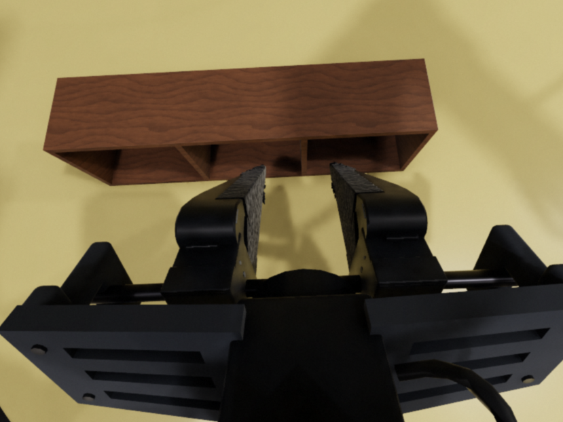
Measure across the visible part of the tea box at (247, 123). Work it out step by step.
Physical size: about 24.0 cm
Edge pixels: (46, 134), (435, 113)
Size in pixels = sqrt((435 - 46)^2 + (134 - 113)^2) = 390 px
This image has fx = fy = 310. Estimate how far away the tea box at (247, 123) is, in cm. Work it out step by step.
Depth = focal length * physical size / size in pixels = 310 * 24.0 / 390 = 19.1 cm
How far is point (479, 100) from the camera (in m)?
0.268
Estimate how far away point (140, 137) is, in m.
0.188
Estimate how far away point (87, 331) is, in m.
0.070
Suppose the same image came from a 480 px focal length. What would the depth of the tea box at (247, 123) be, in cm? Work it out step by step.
Depth = focal length * physical size / size in pixels = 480 * 24.0 / 390 = 29.5 cm
